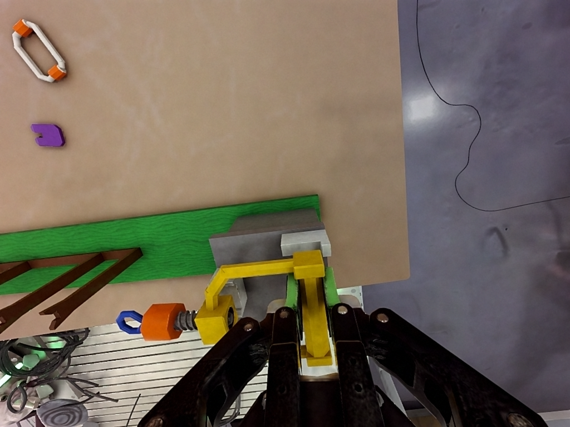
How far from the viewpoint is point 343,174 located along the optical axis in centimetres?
27.2

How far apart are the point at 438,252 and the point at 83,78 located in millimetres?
1596

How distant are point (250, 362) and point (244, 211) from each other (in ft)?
0.63

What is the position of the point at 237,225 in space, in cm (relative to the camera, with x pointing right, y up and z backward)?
(-5.6, -1.4, -25.4)

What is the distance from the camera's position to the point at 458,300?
1387 millimetres

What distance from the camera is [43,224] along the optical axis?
30.9 cm

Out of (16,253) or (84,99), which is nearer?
(84,99)

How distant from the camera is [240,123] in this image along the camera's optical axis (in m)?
0.26

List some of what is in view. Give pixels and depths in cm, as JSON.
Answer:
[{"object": "purple slotted block", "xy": [52, 130], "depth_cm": 25.9}, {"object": "white elongated ring", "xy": [20, 49], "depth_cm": 23.1}, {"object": "stand", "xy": [115, 256], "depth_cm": 30.7}, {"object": "handle", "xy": [216, 306], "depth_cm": 15.8}, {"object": "eye screw", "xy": [152, 328], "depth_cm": 15.6}]

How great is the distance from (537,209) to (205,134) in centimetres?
174.8

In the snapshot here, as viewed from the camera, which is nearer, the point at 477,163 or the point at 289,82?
the point at 289,82

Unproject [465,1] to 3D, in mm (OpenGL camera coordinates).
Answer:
(747, 881, -877)

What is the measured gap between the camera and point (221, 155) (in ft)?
0.88

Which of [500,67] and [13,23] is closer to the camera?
[13,23]

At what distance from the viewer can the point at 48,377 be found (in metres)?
0.59

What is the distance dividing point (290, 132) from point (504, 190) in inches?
57.79

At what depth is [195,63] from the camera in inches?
9.27

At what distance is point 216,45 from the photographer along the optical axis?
0.23 metres
